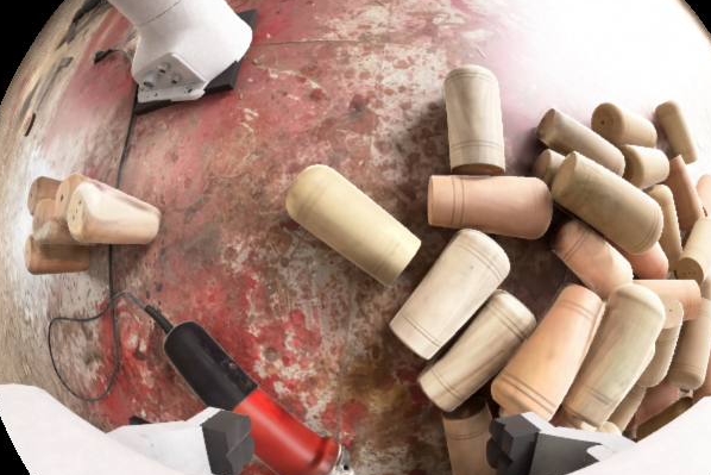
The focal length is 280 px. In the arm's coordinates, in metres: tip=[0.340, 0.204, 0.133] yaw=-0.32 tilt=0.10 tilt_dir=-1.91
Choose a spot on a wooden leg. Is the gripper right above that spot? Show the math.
Wooden leg: at (606, 361)
Spot straight below the gripper: (374, 317)
Error right in the image ≈ 0.199 m
Error up in the image ≈ -0.022 m
Image right, in the arm's axes = (cos(yaw), sin(yaw)) = (cos(-0.32), sin(-0.32)) = (0.949, -0.315)
Image up, in the arm's axes = (-sin(yaw), cos(yaw)) = (0.315, 0.949)
Move = error right * image right + error up * image up = 0.199 * (0.949, -0.315) + (-0.022) * (0.315, 0.949) = (0.182, -0.084) m
Goal = tip + move = (0.340, 0.204) + (0.182, -0.084) = (0.522, 0.120) m
Length of the move = sqrt(0.182^2 + (-0.084)^2) = 0.200 m
Lined up (within 0.02 m)? 0.200 >= 0.02, so no
